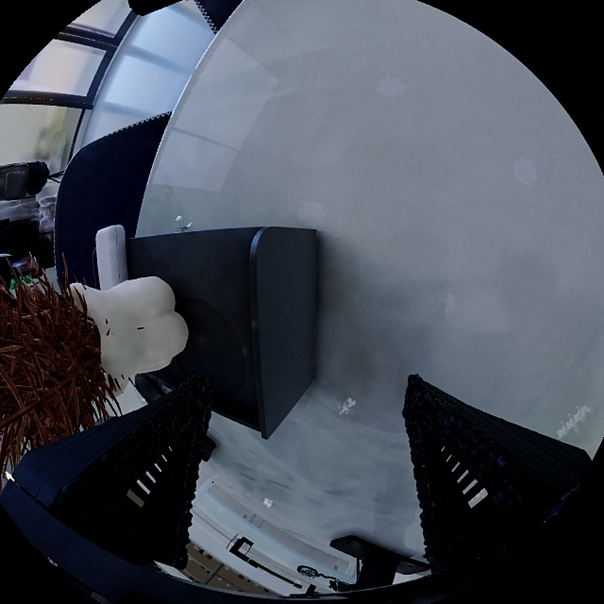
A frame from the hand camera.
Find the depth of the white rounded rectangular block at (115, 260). Looks like 7.3 in.
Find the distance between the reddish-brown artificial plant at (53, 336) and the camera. Its depth is about 2.8 in.
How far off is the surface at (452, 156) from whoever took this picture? That's 5.3 in.
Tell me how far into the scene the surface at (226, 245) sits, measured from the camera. I'd say 5.6 in.
